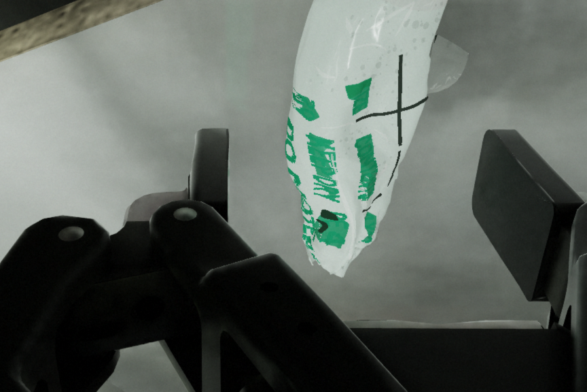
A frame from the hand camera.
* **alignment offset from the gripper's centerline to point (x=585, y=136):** Right: 80 mm, down: 14 mm.
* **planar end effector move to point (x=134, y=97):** Left: 55 mm, up: 2 mm.
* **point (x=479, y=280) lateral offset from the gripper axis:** Right: 74 mm.
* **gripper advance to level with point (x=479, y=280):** 84 mm.
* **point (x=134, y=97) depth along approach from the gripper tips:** 35 mm.
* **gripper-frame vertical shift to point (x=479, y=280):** Down: 96 mm.
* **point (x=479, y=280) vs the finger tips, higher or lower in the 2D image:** Lower.
